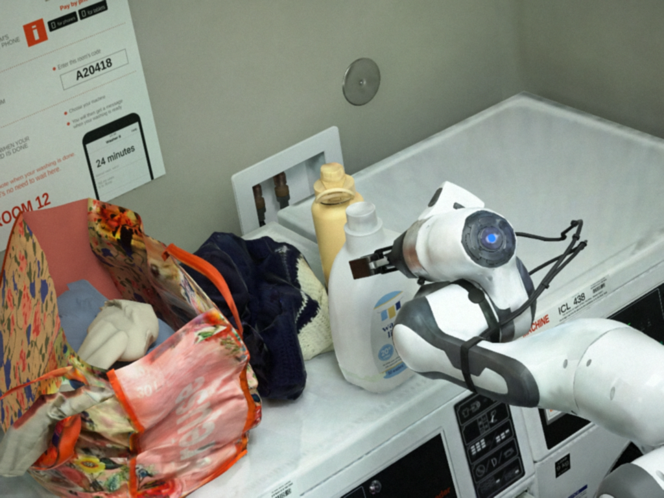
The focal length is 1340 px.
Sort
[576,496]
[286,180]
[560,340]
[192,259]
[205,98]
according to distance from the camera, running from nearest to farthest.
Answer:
[560,340] < [192,259] < [576,496] < [205,98] < [286,180]

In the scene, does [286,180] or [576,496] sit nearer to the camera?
[576,496]

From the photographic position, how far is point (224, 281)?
6.639 ft

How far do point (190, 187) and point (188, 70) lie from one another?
24.0cm

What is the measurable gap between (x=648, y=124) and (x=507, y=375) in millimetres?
1518

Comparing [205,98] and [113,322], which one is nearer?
[113,322]

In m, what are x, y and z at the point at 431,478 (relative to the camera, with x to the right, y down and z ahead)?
(0.157, 0.362, 2.115)

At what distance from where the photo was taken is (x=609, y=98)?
9.552 ft

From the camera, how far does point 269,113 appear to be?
2.738 meters

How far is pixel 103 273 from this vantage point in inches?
90.75

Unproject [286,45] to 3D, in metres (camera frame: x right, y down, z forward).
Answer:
(-0.093, -0.411, 2.711)

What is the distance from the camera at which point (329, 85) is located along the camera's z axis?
282.0cm

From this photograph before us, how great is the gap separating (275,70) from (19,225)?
2.516 ft

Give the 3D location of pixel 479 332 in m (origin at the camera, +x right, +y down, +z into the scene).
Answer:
(0.177, 0.101, 1.608)

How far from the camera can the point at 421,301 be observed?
1.617m

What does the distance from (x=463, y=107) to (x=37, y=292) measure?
1364 mm

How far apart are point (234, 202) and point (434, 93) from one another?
0.576m

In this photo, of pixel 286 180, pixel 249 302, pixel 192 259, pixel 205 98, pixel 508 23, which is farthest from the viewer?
pixel 508 23

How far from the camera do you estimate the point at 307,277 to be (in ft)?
7.478

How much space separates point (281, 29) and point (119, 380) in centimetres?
108.5

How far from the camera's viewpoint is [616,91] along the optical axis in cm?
288.4

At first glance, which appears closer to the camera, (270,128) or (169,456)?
(169,456)

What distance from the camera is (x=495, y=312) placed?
161.8 cm
